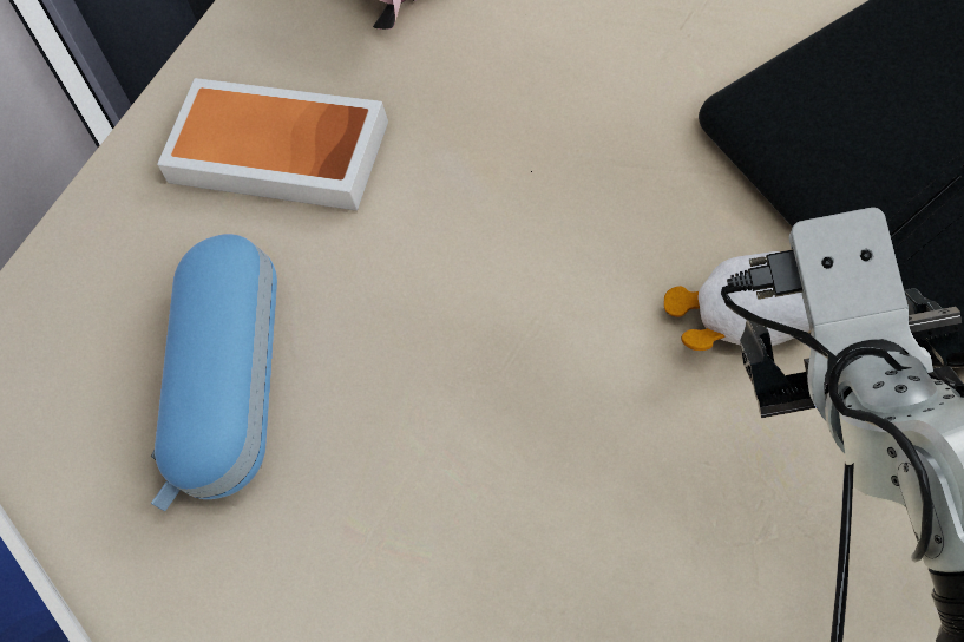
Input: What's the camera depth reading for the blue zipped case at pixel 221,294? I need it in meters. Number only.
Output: 1.178
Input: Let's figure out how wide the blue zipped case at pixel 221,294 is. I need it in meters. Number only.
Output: 0.078
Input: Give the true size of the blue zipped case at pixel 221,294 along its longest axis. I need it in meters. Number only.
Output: 0.199
